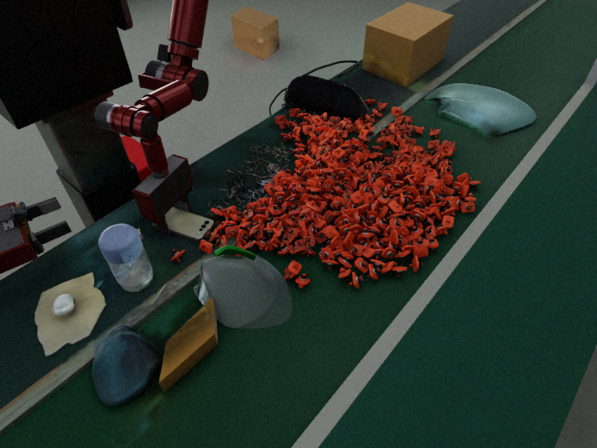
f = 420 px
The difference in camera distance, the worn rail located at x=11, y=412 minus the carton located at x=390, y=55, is -31 in.
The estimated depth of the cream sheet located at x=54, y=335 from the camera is 34 in.
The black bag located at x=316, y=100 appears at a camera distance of 56 in.
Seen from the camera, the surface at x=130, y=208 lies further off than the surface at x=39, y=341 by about 11 in.
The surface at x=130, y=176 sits 46 in from the camera.
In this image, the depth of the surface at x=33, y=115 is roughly 36 in.
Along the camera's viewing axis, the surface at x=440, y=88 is 61 in out.
